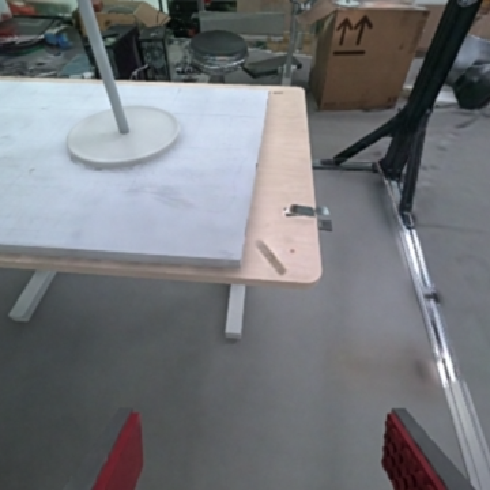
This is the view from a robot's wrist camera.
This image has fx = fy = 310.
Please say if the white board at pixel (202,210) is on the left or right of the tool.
left
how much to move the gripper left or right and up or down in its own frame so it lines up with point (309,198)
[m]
0.105 to the right, 0.075 up
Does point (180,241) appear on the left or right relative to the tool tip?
left
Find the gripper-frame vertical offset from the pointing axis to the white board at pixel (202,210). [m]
0.058 up
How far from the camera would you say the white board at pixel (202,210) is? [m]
0.458
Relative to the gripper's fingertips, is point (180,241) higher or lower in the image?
higher
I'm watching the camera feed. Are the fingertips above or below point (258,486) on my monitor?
above
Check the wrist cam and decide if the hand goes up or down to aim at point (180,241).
up
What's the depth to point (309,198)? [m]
0.507
